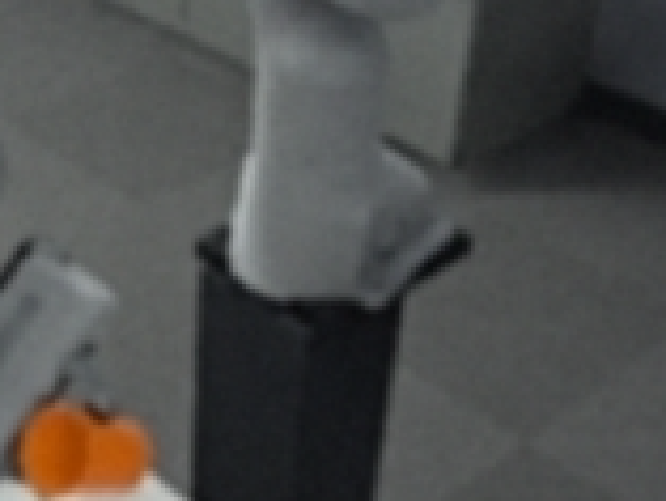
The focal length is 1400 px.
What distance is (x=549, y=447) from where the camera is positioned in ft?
7.664

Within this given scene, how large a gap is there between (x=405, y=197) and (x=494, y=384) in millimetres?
1200

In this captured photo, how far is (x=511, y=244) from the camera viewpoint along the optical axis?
9.243ft

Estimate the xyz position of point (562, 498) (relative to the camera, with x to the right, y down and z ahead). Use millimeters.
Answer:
(346, 384, 2241)

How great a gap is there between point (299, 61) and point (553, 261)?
1675mm

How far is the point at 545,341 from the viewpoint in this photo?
256.8 cm

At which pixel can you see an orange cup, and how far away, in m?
(61, 464), 1.006 m

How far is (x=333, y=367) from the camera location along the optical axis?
1325 mm

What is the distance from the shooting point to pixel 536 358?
99.44 inches

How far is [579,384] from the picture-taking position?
8.131 feet

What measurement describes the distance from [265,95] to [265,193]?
0.301ft

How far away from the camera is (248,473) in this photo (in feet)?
4.634

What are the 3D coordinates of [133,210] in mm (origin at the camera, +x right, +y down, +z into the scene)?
(-401, -82, 2811)

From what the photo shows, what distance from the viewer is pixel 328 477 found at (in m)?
1.418
